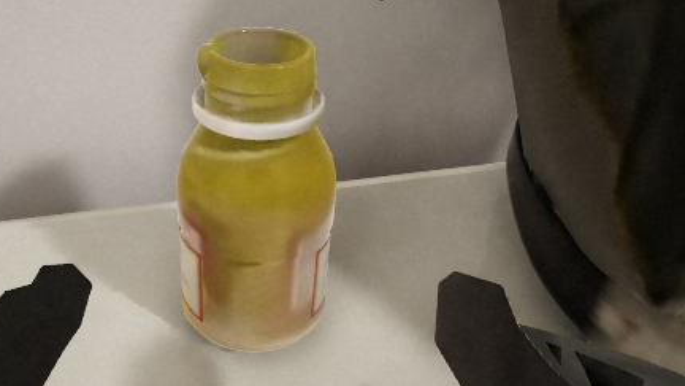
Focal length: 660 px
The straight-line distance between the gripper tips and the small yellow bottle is 3.3 cm.
